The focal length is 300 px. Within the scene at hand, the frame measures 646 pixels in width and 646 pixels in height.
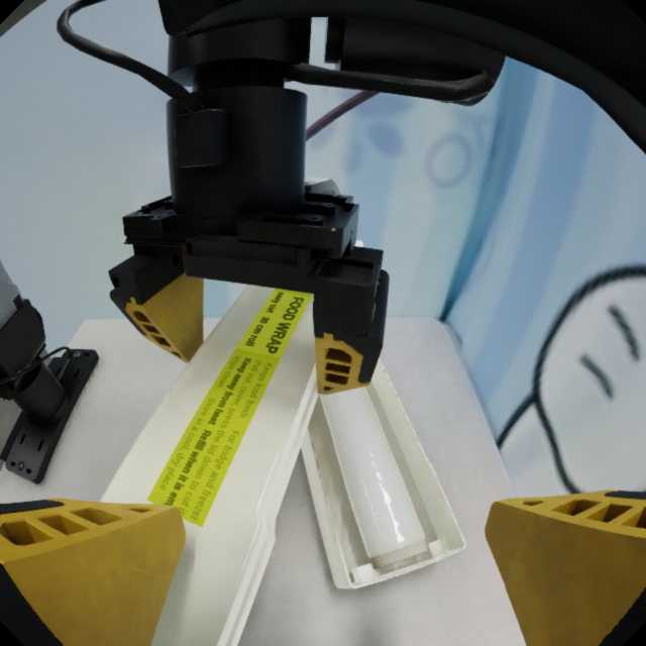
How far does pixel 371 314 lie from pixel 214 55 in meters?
0.102

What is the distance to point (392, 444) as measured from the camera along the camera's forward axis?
26.2cm

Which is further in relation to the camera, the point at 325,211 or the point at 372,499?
the point at 372,499

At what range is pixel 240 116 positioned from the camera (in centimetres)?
7.8

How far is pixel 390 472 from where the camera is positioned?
7.53 inches

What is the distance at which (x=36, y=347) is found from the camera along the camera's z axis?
0.209m

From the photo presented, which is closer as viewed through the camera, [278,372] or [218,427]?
[218,427]

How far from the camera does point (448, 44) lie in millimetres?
65

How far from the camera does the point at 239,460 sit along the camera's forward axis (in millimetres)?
116

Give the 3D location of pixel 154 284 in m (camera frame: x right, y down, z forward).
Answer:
(-0.084, -0.019, 0.134)

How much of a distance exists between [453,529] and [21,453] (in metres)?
0.433

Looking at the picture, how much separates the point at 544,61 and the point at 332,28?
0.351 ft

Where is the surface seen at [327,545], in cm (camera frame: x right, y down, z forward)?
(0.3, 16.1, 17.9)

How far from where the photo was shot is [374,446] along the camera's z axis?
0.678 feet

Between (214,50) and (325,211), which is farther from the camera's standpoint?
(325,211)

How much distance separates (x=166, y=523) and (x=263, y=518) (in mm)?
49

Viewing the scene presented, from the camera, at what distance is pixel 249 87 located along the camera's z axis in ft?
0.242
